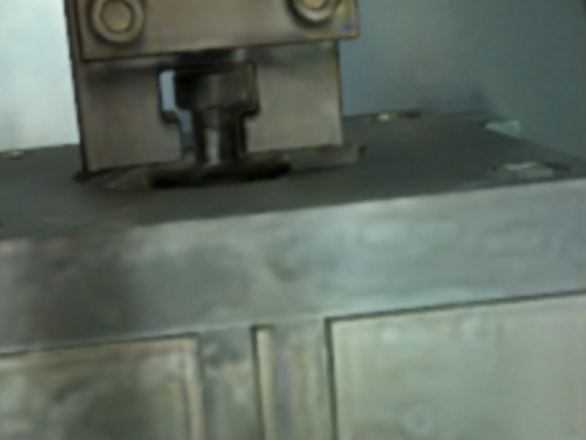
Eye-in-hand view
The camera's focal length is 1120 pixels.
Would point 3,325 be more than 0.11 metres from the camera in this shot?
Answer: yes
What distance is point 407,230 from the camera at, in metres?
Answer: Roughly 0.138 metres from the viewpoint.
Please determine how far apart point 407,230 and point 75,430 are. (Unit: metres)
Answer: Somewhere around 0.047 metres.
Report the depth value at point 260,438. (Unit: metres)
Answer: Roughly 0.141 metres from the viewpoint.
